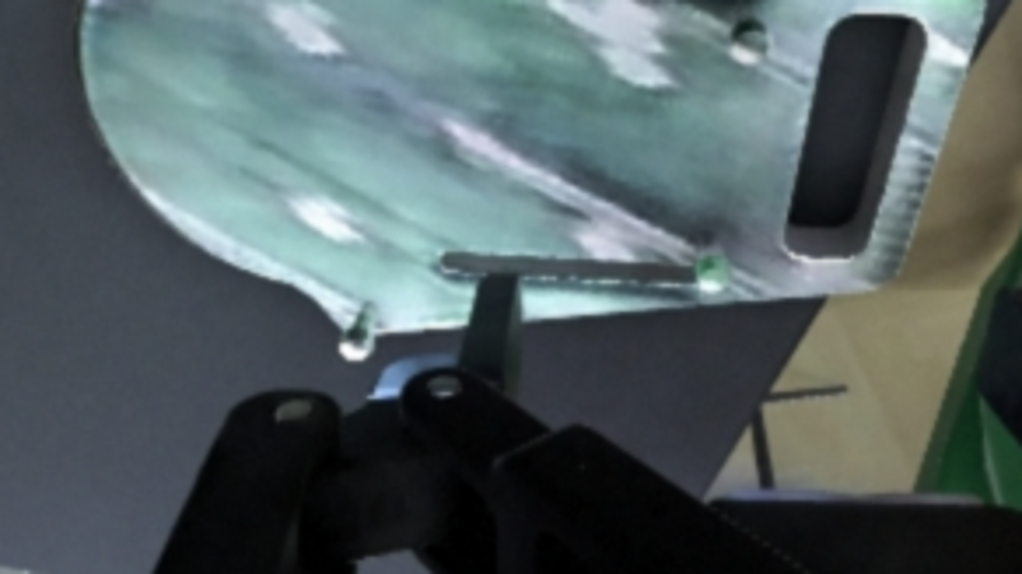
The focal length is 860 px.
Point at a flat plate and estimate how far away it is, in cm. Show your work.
Pixel: (586, 138)
Edge pixels: (75, 7), (916, 223)
Apparent span = sqrt((916 - 75)^2 + (223 - 7)^2) = 868 px
Physical span: about 27.9 cm
Distance from the camera = focal length * physical span / apparent span = 860 * 27.9 / 868 = 27.6 cm
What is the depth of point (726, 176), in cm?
28.6
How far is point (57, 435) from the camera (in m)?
0.42
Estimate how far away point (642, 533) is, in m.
0.08
